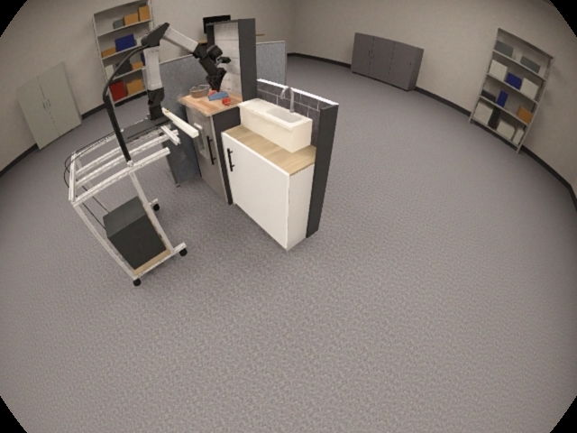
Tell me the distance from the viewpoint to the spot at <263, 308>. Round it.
0.97 m
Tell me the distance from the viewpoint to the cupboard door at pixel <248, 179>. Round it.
1.07 m
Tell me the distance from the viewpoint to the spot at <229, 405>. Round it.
0.67 m
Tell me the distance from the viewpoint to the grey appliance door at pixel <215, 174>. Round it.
1.27 m
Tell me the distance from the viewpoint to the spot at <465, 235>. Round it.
1.26 m
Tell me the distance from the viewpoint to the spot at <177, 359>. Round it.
0.78 m
